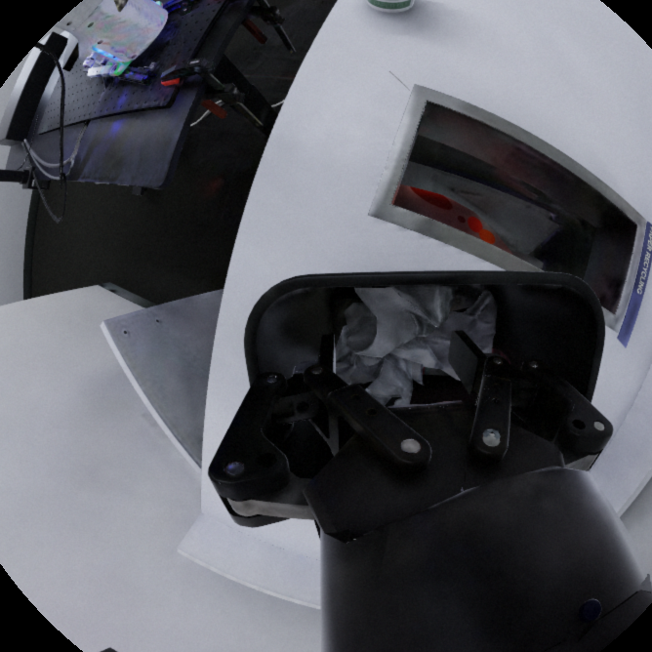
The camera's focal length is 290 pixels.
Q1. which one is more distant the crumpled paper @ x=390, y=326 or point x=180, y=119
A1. point x=180, y=119

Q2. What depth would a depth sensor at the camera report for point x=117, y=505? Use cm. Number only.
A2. 37.2

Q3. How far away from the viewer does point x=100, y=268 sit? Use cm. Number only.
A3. 138.1

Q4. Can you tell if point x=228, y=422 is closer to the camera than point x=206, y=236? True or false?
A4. True.

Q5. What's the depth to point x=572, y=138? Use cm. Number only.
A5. 19.1

